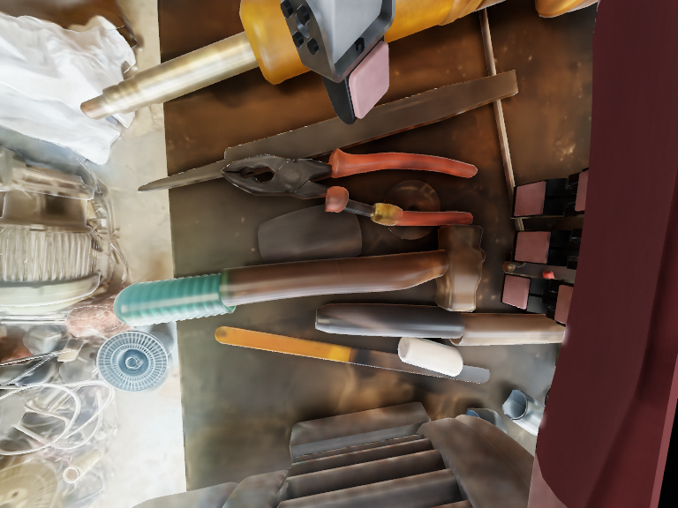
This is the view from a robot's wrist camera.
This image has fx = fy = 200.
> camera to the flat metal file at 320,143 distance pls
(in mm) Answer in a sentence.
From the viewpoint of this photo, the flat metal file at 320,143 is 170 millimeters away.
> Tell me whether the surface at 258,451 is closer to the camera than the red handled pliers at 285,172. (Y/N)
N.
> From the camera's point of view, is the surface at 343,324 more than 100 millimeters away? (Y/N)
Y.
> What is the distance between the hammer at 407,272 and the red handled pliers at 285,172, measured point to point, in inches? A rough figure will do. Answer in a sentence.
The hammer at 407,272 and the red handled pliers at 285,172 sit about 5 inches from each other.
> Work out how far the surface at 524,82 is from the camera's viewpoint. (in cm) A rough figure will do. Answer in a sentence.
The surface at 524,82 is at a depth of 18 centimeters.
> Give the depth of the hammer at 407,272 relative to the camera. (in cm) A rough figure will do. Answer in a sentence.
The distance from the camera to the hammer at 407,272 is 16 centimeters.
